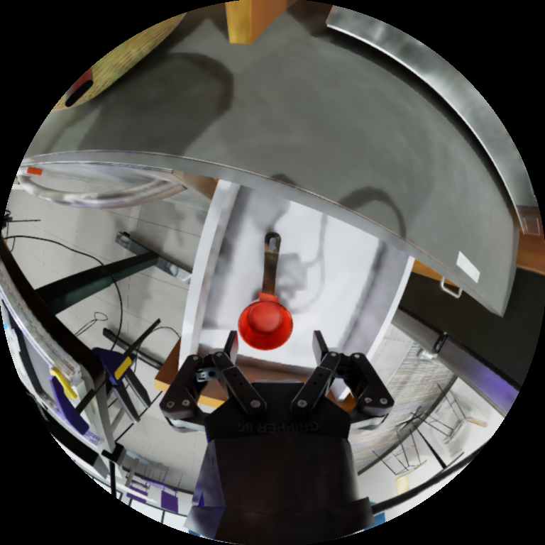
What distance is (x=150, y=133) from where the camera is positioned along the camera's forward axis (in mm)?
83

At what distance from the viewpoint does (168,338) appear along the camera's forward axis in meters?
1.020

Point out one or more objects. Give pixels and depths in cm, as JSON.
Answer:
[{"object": "red utensil", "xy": [276, 329], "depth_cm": 24.1}, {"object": "curved metal bar", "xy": [170, 186], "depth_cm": 17.1}]

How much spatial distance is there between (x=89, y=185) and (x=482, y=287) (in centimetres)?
175.8

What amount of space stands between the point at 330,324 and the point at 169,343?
3.731 feet

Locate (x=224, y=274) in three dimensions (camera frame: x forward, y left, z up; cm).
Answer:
(23.0, 5.9, -0.2)

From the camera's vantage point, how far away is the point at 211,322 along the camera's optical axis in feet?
0.793

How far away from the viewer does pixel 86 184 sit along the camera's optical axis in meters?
0.744

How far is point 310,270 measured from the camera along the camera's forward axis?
0.238m

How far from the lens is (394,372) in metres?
1.277

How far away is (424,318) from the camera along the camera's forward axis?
429mm

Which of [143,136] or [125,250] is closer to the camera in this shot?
[143,136]

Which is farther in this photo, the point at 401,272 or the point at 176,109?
the point at 401,272

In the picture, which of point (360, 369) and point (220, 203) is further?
point (220, 203)

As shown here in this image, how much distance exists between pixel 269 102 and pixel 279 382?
18.3cm

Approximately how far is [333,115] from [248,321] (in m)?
0.234

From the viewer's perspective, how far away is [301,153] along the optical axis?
0.316ft

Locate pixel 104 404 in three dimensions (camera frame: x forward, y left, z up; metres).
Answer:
(0.163, 0.271, -0.212)
